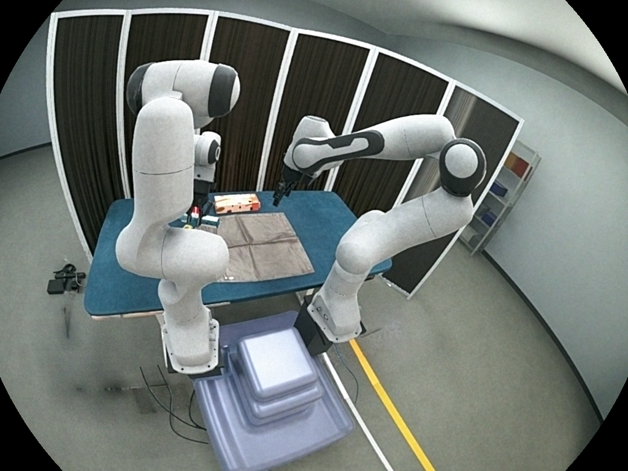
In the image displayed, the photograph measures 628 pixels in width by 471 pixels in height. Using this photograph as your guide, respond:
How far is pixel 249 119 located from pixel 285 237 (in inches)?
39.17

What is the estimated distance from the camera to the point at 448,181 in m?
0.413

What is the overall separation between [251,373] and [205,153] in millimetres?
676

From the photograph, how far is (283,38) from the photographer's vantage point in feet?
3.973

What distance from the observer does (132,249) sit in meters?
0.351

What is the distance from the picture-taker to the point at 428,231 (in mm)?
497

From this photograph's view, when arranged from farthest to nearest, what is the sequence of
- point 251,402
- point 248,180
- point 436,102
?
point 248,180 → point 436,102 → point 251,402

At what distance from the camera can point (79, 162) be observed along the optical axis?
0.802m

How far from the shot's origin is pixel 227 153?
5.209 ft

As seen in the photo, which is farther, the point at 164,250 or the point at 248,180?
the point at 248,180

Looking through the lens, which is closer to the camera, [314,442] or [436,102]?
[314,442]

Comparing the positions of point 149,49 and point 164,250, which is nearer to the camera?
point 164,250

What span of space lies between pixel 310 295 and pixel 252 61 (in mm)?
1455

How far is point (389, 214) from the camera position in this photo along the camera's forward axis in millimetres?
557

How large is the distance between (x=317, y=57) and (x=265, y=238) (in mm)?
1253

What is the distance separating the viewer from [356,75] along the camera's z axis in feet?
4.207

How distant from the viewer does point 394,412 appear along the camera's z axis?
46.31 inches

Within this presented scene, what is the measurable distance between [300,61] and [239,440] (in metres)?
2.118

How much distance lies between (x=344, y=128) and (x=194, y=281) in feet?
4.696

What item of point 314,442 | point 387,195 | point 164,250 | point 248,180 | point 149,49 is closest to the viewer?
point 164,250

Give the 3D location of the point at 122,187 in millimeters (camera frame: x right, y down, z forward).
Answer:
(-1297, -322, 1218)

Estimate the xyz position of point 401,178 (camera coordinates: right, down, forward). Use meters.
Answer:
(0.636, -0.413, 1.615)

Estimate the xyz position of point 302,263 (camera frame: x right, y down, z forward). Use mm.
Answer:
(-48, 118, 998)
